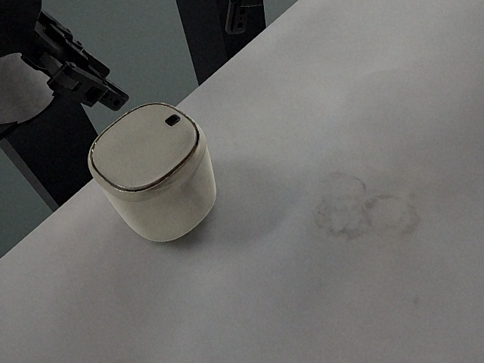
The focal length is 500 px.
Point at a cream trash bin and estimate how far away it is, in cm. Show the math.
Position in the image: (143, 176)
Opposite edges: (121, 116), (198, 224)
Span in the image = √((198 − 121)² + (224 − 116)²) = 133 px
Actual span ≈ 17.0 cm
Depth = focal length × actual span / span in the image = 500 × 17.0 / 133 = 63.9 cm
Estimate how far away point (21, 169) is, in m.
1.01
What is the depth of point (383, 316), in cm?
58.4
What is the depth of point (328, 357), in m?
0.56
